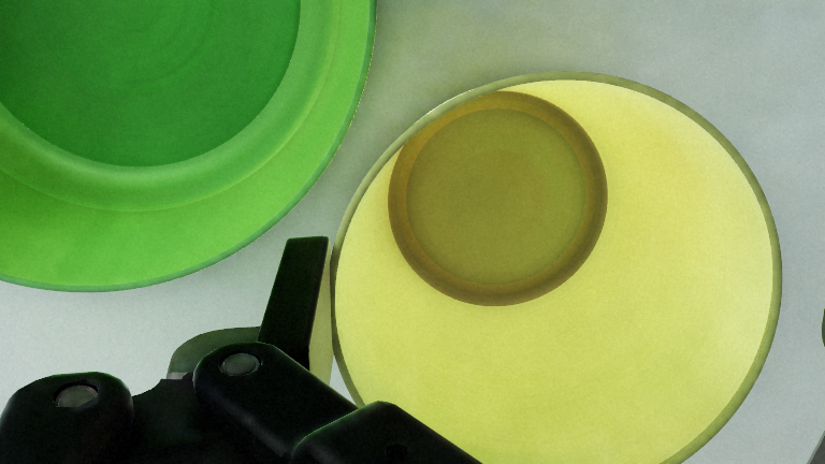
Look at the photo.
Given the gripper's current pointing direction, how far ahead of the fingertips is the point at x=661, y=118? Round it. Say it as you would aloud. one centimetre
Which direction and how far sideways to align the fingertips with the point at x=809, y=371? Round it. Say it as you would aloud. right eight centimetres
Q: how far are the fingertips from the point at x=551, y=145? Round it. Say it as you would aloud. seven centimetres
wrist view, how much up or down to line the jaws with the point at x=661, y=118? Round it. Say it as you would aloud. up two centimetres
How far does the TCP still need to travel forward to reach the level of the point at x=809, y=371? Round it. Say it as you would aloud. six centimetres
